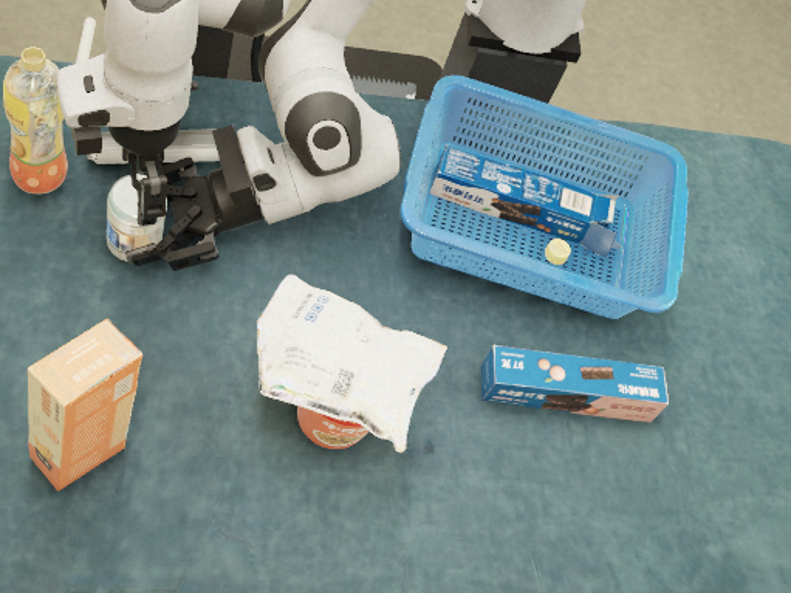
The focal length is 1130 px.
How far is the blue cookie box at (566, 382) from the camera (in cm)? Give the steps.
True size ≈ 22.3 cm
Opposite edges: (481, 372), (668, 396)
Size in the image = √((668 − 481)² + (396 − 372)²) = 189 px
Depth = focal length × true size ÷ size in the image = 1130 × 22.3 ÷ 189 = 133.3 cm
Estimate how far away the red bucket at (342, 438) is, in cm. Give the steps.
True size ≈ 6.9 cm
Opposite edges: (298, 422), (357, 441)
Size in the image = √((357 − 298)² + (441 − 422)²) = 62 px
Depth = focal length × true size ÷ size in the image = 1130 × 6.9 ÷ 62 = 125.8 cm
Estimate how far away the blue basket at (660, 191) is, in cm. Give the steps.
True size ≈ 35.7 cm
Opposite edges: (411, 157), (684, 244)
Size in the image = √((684 − 411)² + (244 − 157)²) = 287 px
Depth = focal length × true size ÷ size in the image = 1130 × 35.7 ÷ 287 = 140.6 cm
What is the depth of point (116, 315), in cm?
131.1
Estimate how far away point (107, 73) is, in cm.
110.7
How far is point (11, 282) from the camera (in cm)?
130.7
